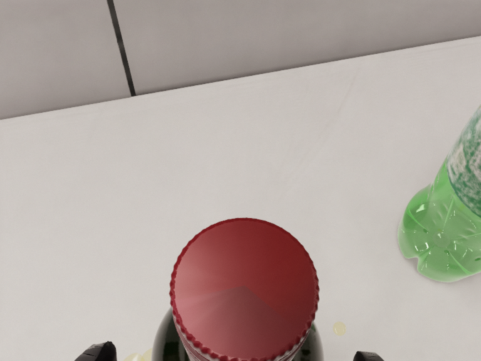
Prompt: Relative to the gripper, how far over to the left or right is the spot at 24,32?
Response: left: 13.5 cm

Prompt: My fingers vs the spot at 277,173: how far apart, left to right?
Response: right: 2.7 cm

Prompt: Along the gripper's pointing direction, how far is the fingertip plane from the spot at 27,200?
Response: 25.0 cm

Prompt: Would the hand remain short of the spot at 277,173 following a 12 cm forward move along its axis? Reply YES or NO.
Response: YES

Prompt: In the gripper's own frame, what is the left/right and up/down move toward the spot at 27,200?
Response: left: 14.9 cm / down: 3.6 cm

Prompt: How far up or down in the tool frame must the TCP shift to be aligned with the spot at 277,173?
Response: down: 2.1 cm

